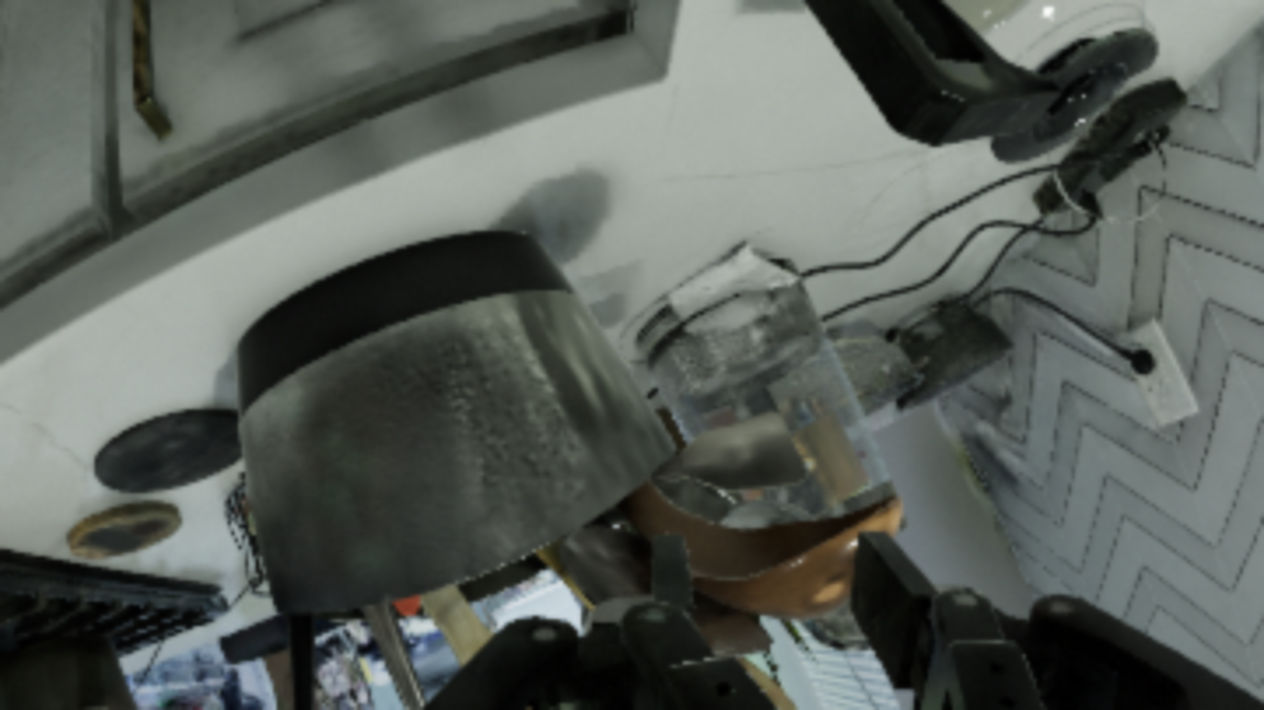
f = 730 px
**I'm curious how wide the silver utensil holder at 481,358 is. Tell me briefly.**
Something like 18.6 cm.

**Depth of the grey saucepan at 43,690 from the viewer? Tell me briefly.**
The grey saucepan at 43,690 sits about 49.8 cm away.

